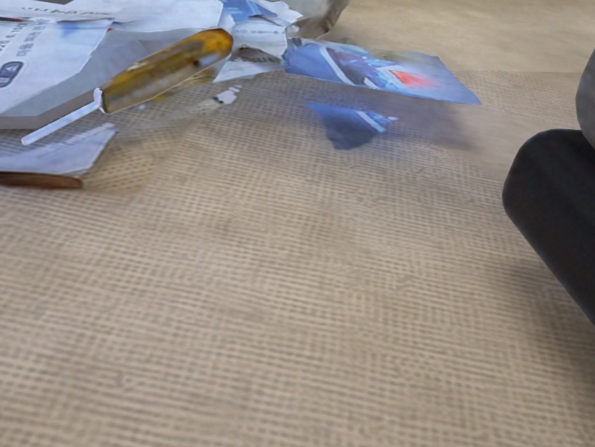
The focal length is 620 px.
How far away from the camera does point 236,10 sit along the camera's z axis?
62.6 centimetres

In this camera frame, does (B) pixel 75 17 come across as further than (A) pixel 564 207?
Yes

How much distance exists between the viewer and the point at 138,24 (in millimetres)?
526

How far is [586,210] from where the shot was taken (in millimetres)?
332

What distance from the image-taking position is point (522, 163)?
38.4 cm

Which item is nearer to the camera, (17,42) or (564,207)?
(564,207)

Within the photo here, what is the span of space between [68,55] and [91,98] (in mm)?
94

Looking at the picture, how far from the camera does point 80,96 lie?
0.526 metres

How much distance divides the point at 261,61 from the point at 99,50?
0.486 feet

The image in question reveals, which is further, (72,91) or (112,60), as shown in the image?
(112,60)

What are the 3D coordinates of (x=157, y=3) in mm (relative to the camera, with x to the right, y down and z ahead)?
(-130, -203, 574)

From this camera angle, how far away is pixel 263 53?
0.574m

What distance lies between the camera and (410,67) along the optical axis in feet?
2.123

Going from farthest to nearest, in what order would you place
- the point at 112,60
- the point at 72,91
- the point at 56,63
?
the point at 112,60 > the point at 72,91 > the point at 56,63

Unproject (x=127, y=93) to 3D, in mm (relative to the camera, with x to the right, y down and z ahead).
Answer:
(-132, -101, 483)

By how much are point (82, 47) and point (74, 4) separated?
10.9 cm

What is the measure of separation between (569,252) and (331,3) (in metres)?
0.482

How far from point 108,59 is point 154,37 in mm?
91

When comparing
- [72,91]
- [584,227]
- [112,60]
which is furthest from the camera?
[112,60]

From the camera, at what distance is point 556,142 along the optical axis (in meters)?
0.371

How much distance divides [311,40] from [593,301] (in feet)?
1.385

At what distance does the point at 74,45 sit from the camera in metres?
0.465

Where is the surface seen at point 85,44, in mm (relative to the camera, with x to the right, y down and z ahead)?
(-159, -134, 465)
